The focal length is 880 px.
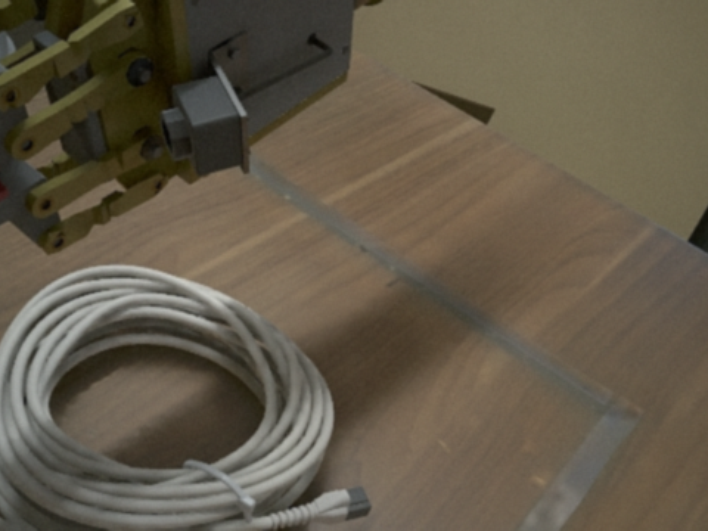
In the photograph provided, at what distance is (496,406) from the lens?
0.497 meters

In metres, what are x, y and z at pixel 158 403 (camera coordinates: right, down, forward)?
(-0.099, 0.070, 0.448)

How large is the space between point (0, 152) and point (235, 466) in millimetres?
177

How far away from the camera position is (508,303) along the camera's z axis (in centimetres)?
57.0

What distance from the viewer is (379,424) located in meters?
0.468

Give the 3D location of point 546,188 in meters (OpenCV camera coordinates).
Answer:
(0.152, -0.061, 0.690)

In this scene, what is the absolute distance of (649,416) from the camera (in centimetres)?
51.7

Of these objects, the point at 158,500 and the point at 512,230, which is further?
the point at 512,230

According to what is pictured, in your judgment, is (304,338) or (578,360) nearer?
(304,338)

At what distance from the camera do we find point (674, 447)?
0.502 metres

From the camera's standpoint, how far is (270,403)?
0.415m

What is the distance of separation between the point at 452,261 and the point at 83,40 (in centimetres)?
36.2

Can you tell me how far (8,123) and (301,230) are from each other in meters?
0.321

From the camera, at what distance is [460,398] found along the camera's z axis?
1.624ft

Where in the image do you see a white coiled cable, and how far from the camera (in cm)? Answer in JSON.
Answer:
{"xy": [223, 496], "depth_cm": 36.9}

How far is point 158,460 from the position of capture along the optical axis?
422 mm

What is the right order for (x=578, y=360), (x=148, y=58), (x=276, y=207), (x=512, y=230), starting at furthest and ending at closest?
(x=512, y=230) → (x=276, y=207) → (x=578, y=360) → (x=148, y=58)

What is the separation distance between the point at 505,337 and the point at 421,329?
5.5 centimetres
